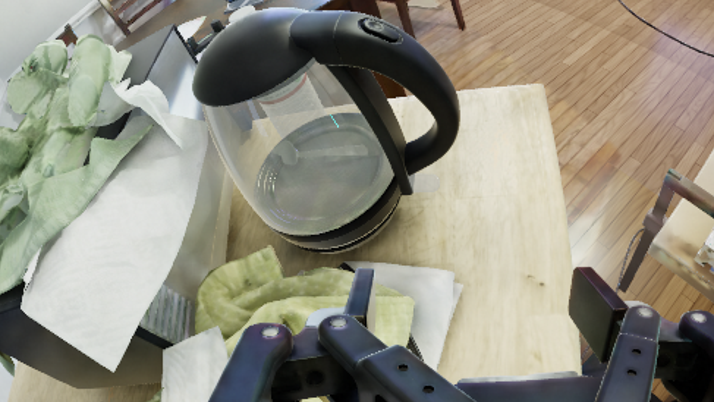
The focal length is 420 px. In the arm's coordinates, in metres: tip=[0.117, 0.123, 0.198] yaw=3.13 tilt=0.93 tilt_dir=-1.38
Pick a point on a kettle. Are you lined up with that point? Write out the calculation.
Kettle: at (354, 162)
Where the gripper would land, going straight down: (494, 373)
Error right in the picture ≈ -0.090 m
Error up in the picture ≈ 0.145 m
Picture right, in the arm's axes = (cos(yaw), sin(yaw)) = (cos(3.13), sin(3.13)) = (-1.000, 0.012)
Picture up, in the arm's axes = (-sin(yaw), cos(yaw)) = (-0.012, -1.000)
Move = error right · picture right + error up · picture up = -0.090 · (-1.000, 0.012) + 0.145 · (-0.012, -1.000) = (0.088, -0.146) m
Target = tip + move = (0.117, 0.123) + (0.088, -0.146) = (0.205, -0.023) m
Length of the move = √(0.088² + (-0.146)²) = 0.170 m
Lined up (within 0.02 m)? 0.170 ≥ 0.02, so no
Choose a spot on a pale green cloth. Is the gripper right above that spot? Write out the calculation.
Pale green cloth: at (24, 181)
Where the gripper would land, going straight down: (494, 373)
Error right in the picture ≈ -0.343 m
Error up in the picture ≈ 0.084 m
Picture right, in the arm's axes = (cos(yaw), sin(yaw)) = (cos(3.13), sin(3.13)) = (-1.000, 0.012)
Picture up, in the arm's axes = (-sin(yaw), cos(yaw)) = (-0.012, -1.000)
Move = error right · picture right + error up · picture up = -0.343 · (-1.000, 0.012) + 0.084 · (-0.012, -1.000) = (0.342, -0.088) m
Target = tip + move = (0.117, 0.123) + (0.342, -0.088) = (0.459, 0.035) m
Length of the move = √(0.342² + (-0.088)²) = 0.353 m
Lined up (within 0.02 m)? 0.353 ≥ 0.02, so no
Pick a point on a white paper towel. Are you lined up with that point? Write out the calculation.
White paper towel: at (156, 204)
Where the gripper would land, going straight down: (494, 373)
Error right in the picture ≈ -0.220 m
Error up in the picture ≈ 0.083 m
Picture right, in the arm's axes = (cos(yaw), sin(yaw)) = (cos(3.13), sin(3.13)) = (-1.000, 0.012)
Picture up, in the arm's axes = (-sin(yaw), cos(yaw)) = (-0.012, -1.000)
Move = error right · picture right + error up · picture up = -0.220 · (-1.000, 0.012) + 0.083 · (-0.012, -1.000) = (0.219, -0.086) m
Target = tip + move = (0.117, 0.123) + (0.219, -0.086) = (0.336, 0.037) m
Length of the move = √(0.219² + (-0.086)²) = 0.235 m
Lined up (within 0.02 m)? 0.235 ≥ 0.02, so no
